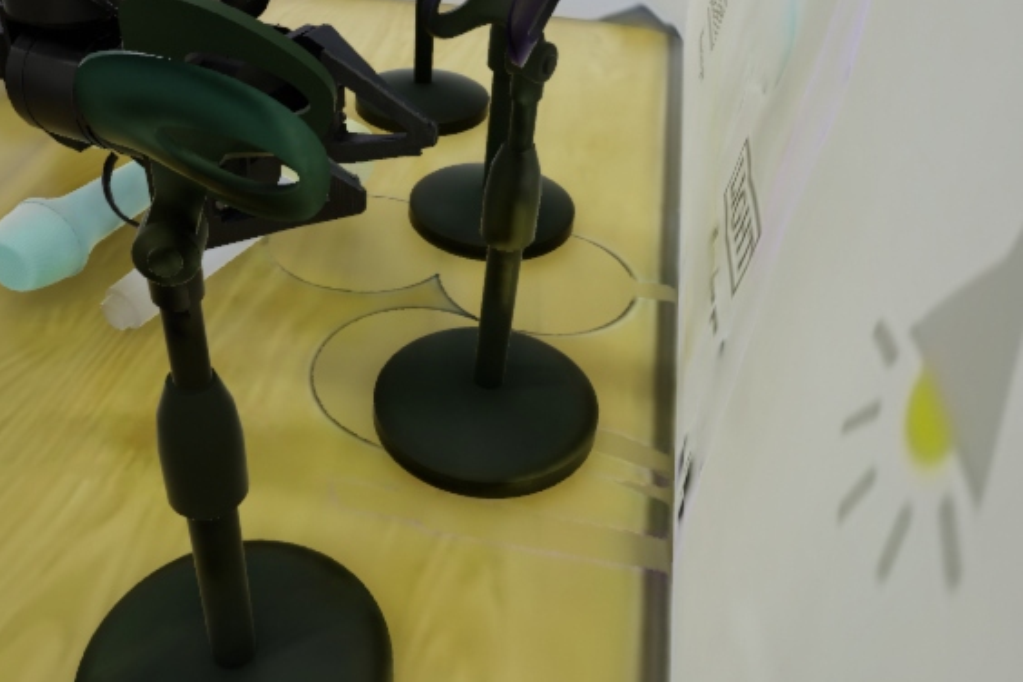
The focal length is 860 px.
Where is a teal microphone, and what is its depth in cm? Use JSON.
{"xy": [49, 256], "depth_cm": 48.7}
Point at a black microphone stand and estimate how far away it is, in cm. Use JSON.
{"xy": [457, 410], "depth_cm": 42.0}
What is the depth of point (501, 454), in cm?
40.5
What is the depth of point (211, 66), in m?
0.382
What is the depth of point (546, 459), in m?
0.406
